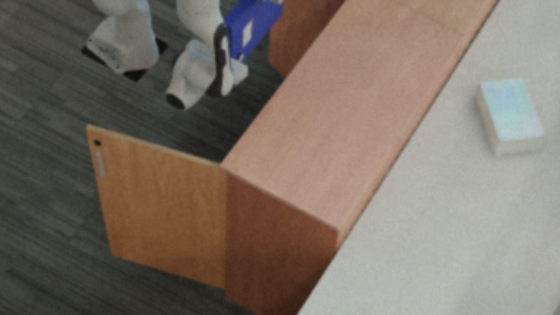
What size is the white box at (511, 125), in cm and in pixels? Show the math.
Physical span ≈ 26.7 cm
Edge pixels: (496, 79), (521, 152)
Span in the image = √((521 − 496)² + (152 − 79)²) = 77 px
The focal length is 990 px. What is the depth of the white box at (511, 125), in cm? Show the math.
Depth = focal length × physical span / span in the image = 990 × 26.7 / 77 = 343.3 cm
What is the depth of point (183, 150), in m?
4.01
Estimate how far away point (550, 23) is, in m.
3.66
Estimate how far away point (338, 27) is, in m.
3.30
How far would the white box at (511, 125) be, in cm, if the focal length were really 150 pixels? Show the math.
Depth = focal length × physical span / span in the image = 150 × 26.7 / 77 = 52.0 cm
